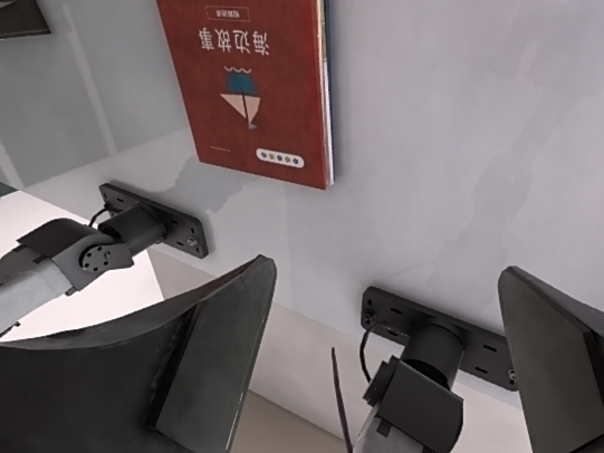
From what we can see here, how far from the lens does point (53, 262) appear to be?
1.671 ft

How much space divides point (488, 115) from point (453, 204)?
8.8 centimetres

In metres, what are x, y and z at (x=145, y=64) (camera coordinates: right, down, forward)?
(-0.163, -0.185, 0.478)

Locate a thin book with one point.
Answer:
(325, 60)

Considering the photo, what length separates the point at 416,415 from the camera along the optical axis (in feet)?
0.984

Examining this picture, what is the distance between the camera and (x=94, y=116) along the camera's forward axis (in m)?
0.594

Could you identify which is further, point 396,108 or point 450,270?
point 450,270

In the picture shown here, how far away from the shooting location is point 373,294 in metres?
0.437

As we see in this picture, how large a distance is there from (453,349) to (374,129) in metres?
0.241

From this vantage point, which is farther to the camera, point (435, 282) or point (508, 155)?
point (435, 282)

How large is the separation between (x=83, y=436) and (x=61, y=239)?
51.6 cm

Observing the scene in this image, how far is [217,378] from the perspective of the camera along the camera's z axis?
0.108m

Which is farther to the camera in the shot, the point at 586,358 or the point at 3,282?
the point at 3,282

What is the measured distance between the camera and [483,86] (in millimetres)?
269

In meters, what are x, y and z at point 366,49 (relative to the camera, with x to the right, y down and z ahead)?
(0.060, -0.148, 0.312)

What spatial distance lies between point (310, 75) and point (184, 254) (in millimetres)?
420

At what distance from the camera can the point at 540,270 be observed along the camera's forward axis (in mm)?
311

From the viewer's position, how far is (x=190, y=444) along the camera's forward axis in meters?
0.096
